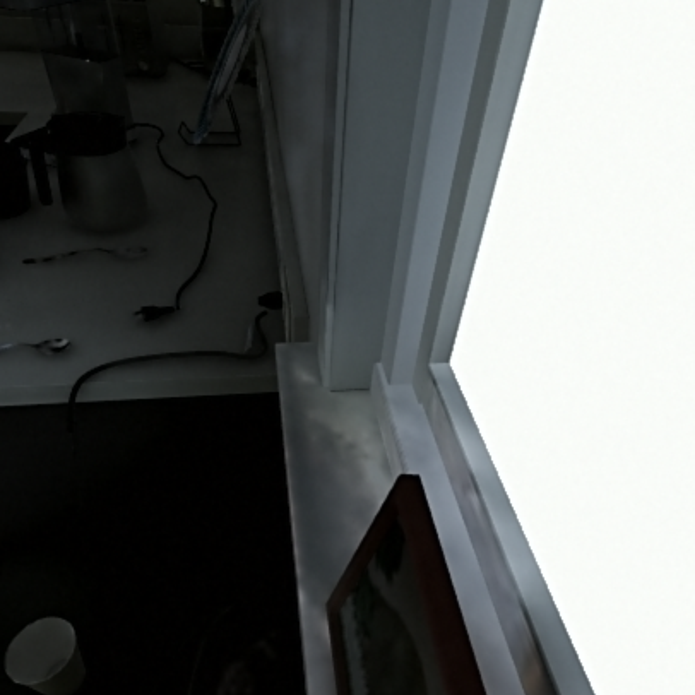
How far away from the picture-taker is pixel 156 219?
1.12m

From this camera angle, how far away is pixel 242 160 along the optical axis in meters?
1.39

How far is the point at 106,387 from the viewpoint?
755 mm

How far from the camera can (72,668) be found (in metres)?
0.73

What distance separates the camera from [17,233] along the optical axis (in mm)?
1043

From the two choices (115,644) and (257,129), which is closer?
(115,644)

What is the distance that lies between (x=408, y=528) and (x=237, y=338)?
629mm

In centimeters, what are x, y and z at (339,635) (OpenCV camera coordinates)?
(-0.6, 18.9, 33.4)

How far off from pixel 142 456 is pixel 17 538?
12.84 inches

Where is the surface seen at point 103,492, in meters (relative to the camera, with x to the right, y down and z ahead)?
(-0.423, 0.256, 0.914)

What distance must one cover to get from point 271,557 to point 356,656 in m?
0.71

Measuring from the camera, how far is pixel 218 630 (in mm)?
648

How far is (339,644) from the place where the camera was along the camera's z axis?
330 millimetres

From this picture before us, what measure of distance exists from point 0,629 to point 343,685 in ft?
2.66

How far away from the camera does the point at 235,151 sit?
1.43m
